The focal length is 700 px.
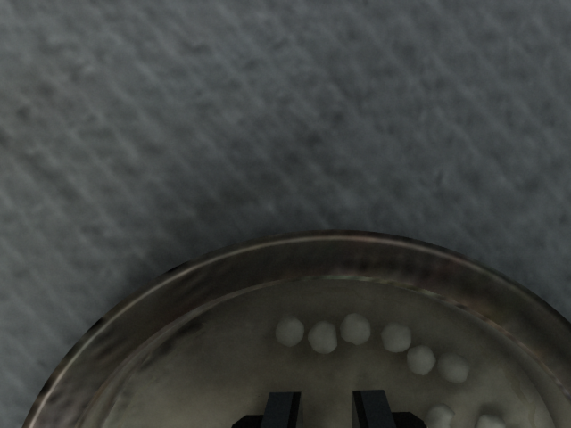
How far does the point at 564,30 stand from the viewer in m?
0.17

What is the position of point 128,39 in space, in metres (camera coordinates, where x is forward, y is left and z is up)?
(0.171, 0.038, 0.042)

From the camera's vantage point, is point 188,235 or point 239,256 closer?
point 239,256

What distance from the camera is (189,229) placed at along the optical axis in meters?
0.17

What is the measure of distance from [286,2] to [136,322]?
0.08m

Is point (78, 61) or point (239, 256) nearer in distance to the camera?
point (239, 256)

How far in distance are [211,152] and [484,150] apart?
0.220 feet

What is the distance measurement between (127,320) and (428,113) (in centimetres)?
8.6

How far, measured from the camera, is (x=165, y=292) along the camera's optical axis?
0.448 feet

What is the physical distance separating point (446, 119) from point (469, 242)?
0.03m

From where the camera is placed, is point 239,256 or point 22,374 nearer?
point 239,256

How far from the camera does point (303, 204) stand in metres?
0.17

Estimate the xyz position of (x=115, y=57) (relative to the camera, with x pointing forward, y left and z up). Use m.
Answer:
(0.171, 0.041, 0.038)

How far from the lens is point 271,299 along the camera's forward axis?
0.15 m

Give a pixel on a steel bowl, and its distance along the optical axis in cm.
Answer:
[144, 317], 13.8 cm

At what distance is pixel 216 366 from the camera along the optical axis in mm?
155

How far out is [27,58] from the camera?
17.2cm

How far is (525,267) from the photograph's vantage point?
17.2 cm
